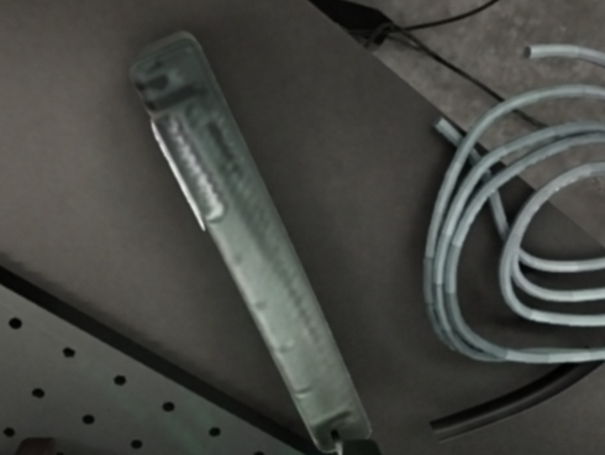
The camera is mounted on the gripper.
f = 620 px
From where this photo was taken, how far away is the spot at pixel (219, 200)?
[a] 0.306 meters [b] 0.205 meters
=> [b]
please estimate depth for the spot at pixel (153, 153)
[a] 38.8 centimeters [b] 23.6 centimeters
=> [b]
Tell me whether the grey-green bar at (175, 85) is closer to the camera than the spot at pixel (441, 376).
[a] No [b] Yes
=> [b]
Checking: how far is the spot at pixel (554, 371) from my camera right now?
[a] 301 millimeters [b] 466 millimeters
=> [a]
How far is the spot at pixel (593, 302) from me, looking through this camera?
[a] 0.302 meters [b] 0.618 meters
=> [a]
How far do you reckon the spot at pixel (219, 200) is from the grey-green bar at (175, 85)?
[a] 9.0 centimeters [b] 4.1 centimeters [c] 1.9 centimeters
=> [b]
